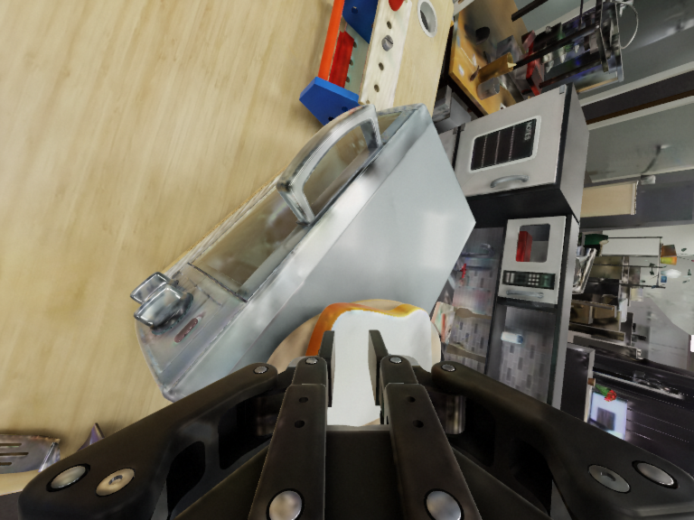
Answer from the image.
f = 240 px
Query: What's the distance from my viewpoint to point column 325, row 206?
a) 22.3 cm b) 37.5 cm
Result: a
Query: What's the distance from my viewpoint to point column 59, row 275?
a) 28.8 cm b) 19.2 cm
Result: a
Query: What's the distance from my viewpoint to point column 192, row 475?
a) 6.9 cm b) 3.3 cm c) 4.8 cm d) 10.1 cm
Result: a
